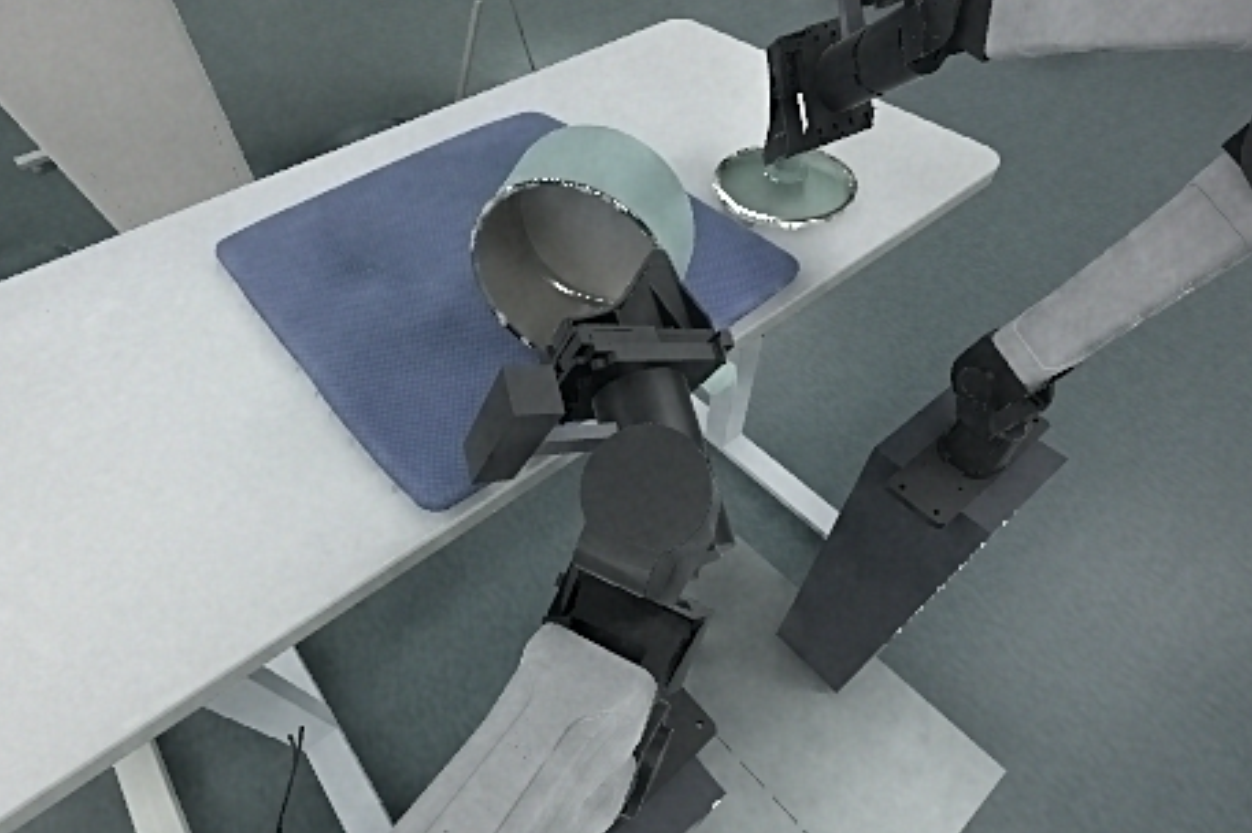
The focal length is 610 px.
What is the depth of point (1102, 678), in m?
1.14
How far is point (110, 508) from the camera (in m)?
0.51
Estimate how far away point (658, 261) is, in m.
0.40
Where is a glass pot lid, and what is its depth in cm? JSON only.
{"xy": [828, 195], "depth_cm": 69.4}
